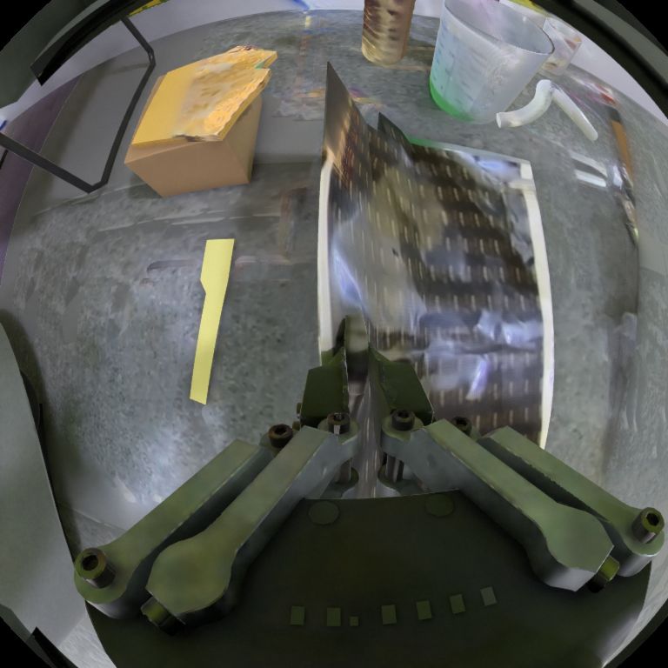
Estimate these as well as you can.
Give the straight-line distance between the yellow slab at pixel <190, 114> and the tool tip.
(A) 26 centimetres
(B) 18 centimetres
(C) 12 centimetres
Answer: A
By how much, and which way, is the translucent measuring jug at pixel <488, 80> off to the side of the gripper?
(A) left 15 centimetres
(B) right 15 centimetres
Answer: B
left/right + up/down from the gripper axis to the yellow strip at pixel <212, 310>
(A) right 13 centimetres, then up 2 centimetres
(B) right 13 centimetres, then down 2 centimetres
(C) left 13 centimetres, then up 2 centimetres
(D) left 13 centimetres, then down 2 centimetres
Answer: D
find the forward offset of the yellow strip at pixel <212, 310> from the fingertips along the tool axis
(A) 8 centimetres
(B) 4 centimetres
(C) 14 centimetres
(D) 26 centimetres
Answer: C
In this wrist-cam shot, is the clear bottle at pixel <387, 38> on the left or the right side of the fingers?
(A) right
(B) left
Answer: A
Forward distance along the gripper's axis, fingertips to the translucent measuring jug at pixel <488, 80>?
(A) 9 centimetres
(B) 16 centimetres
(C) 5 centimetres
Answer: B
